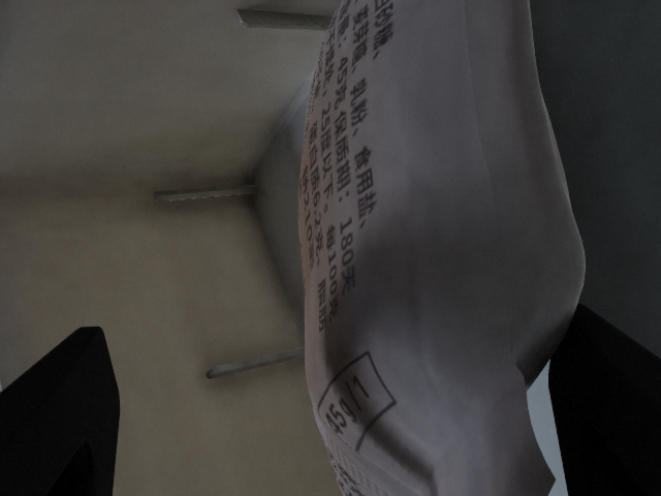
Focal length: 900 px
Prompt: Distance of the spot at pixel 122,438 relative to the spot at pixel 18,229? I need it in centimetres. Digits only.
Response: 6.7

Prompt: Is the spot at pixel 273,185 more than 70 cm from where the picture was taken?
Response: no

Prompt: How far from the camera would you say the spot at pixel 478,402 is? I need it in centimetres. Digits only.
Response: 8.5

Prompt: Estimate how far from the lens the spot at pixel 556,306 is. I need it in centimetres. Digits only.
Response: 9.2

